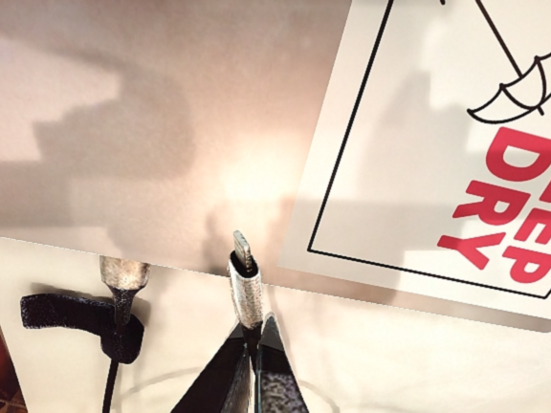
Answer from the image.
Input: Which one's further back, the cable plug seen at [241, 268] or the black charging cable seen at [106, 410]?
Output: It's the black charging cable.
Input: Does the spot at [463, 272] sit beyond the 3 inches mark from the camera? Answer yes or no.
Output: yes
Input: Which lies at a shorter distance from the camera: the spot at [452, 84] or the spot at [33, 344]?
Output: The spot at [452, 84] is closer to the camera.
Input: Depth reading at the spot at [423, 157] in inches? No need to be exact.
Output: Approximately 3 inches.
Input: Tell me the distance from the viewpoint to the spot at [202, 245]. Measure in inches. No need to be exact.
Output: About 4 inches.
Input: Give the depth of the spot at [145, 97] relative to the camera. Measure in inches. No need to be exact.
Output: Around 3 inches.
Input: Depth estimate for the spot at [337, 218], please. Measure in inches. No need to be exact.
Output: I'd say 3 inches.
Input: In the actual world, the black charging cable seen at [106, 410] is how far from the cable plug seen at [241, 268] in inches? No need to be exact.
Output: Close to 5 inches.
